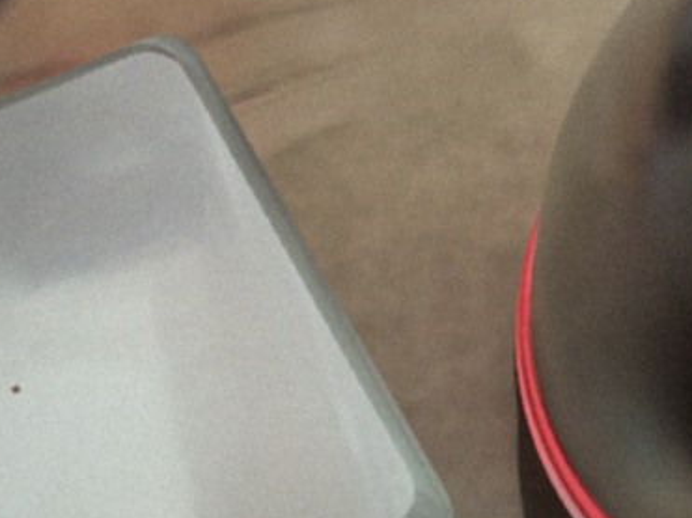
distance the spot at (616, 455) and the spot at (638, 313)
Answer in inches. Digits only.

2.1

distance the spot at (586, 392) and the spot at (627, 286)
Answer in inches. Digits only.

1.8

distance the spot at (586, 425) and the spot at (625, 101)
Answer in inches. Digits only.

3.6

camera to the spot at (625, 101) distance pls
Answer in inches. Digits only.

43.5

